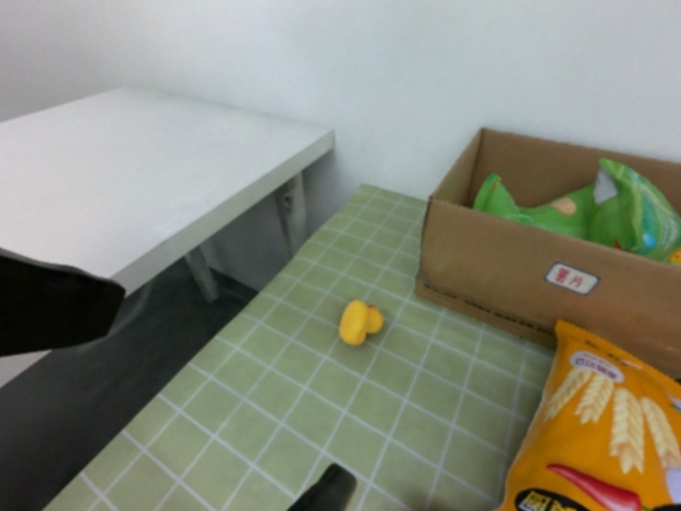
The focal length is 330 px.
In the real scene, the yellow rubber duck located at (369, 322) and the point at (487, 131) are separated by 0.31 meters, point to point.
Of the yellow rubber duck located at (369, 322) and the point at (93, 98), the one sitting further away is the point at (93, 98).
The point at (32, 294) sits 0.10 meters from the camera.
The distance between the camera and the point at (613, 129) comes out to 0.38 meters.
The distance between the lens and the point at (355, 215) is 0.55 meters.
